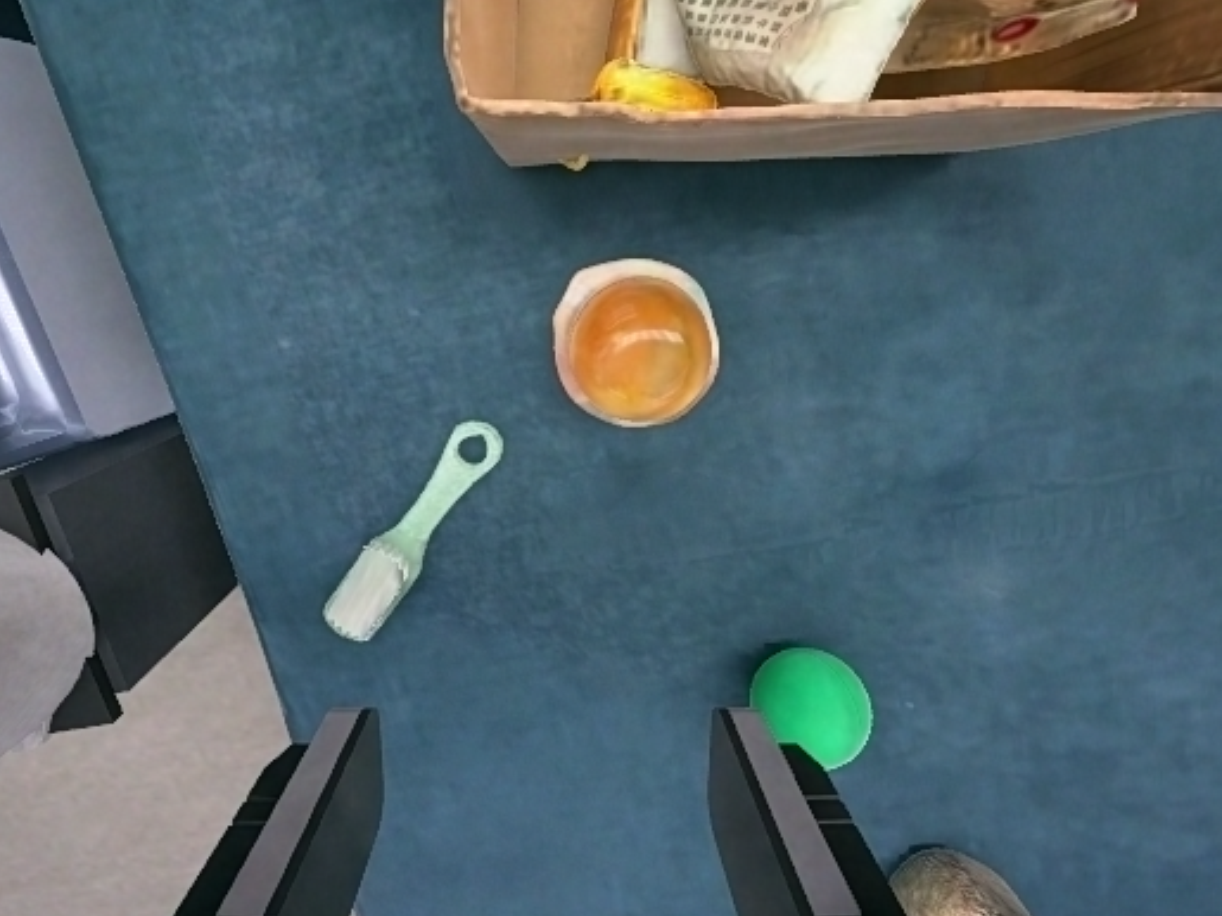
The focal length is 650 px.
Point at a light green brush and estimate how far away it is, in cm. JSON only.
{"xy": [366, 606], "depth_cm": 38.4}
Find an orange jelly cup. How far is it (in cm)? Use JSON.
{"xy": [637, 366], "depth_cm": 30.6}
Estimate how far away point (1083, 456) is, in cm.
36.3
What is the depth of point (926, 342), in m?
0.351
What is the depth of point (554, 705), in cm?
41.5
